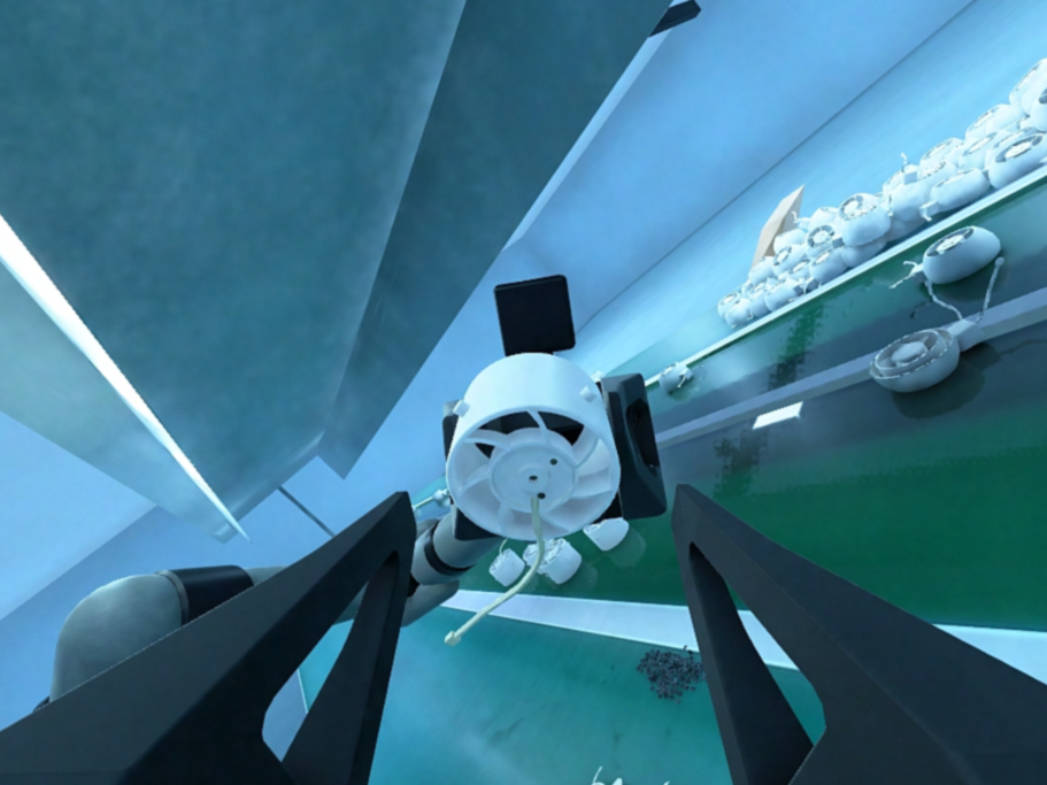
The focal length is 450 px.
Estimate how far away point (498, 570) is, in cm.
72.2
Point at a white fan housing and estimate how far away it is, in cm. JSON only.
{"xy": [530, 471], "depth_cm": 12.7}
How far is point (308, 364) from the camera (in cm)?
178.9
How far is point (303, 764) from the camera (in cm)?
8.4
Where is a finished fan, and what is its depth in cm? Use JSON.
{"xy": [967, 255], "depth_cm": 49.8}
